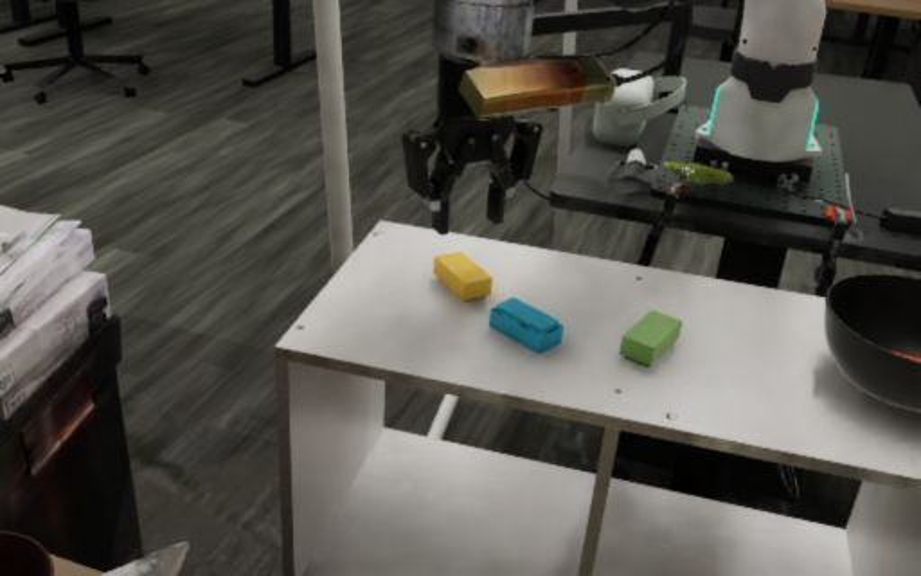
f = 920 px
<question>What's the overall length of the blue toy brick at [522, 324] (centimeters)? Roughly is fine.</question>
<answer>roughly 7 cm</answer>
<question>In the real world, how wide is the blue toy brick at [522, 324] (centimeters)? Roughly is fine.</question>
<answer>roughly 4 cm</answer>
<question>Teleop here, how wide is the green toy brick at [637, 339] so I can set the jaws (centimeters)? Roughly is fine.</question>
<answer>roughly 4 cm</answer>
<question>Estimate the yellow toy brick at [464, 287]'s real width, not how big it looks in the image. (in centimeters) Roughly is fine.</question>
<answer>roughly 4 cm</answer>
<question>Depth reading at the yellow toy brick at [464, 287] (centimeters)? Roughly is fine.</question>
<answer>roughly 91 cm</answer>
